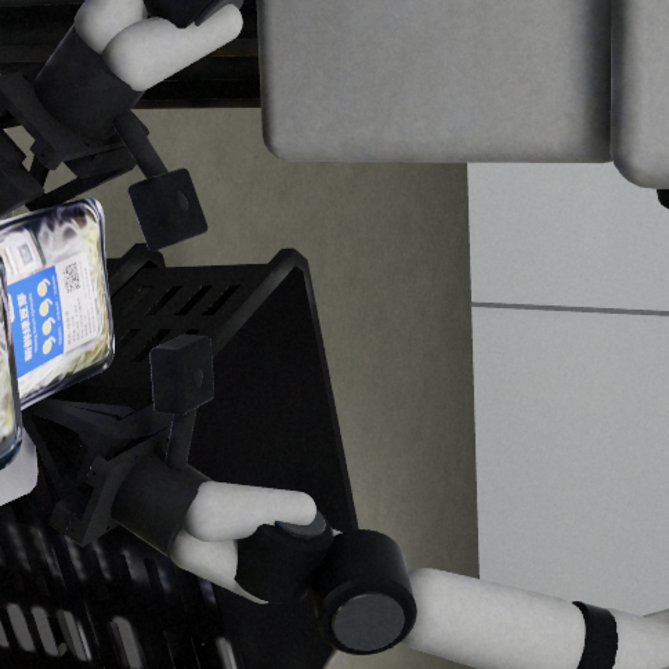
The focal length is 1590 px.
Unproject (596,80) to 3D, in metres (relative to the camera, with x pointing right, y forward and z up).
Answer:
(0.179, 1.106, 0.173)

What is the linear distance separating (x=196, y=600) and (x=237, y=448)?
0.675ft

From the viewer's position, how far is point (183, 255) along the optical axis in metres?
2.791

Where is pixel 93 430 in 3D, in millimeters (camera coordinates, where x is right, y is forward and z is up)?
(-154, 1007, -61)

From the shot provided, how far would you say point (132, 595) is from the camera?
2.246 metres

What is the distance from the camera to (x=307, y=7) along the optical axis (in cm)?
118.6

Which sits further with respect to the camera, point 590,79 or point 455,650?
point 590,79

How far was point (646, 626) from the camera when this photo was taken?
106.3 cm

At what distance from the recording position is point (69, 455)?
105.4 cm

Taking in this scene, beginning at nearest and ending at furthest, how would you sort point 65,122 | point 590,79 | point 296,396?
point 65,122 < point 590,79 < point 296,396

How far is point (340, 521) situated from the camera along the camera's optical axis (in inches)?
91.76

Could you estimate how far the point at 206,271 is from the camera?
7.162ft

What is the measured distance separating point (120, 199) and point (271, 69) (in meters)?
1.425

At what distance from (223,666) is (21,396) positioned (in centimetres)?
110.8

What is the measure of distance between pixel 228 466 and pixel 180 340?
102.6 centimetres

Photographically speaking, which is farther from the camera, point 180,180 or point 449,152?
point 449,152

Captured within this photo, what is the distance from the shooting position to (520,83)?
1.129 meters

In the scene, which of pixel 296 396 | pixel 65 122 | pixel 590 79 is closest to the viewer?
pixel 65 122

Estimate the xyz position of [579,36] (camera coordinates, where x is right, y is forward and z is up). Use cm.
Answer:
(16.7, 110.5, 20.3)

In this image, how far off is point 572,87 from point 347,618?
1.315 ft

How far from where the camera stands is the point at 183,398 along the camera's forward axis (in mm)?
975

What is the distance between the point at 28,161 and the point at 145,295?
35.4 centimetres
